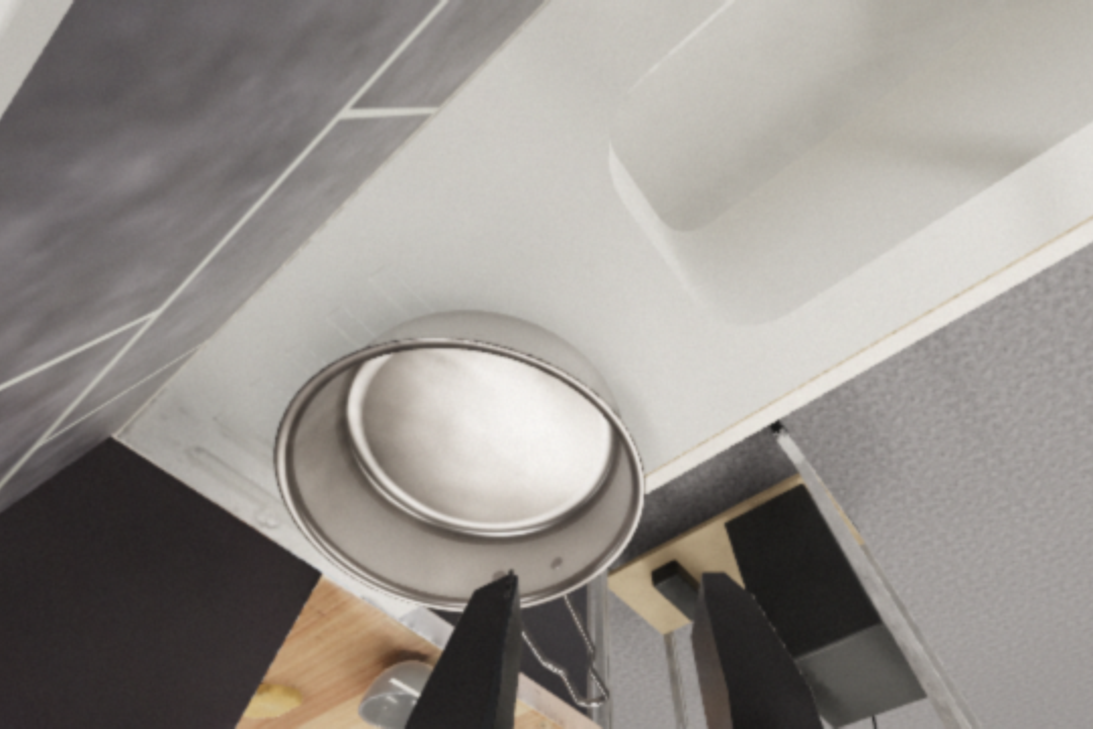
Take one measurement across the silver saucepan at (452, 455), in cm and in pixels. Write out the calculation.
Real size: about 9.6 cm
Endpoints: (312, 377), (623, 550)
Size in pixels = sqrt((623 - 312)^2 + (550 - 377)^2) = 356 px
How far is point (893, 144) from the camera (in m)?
0.165
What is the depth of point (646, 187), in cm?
21.3
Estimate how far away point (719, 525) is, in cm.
88.7
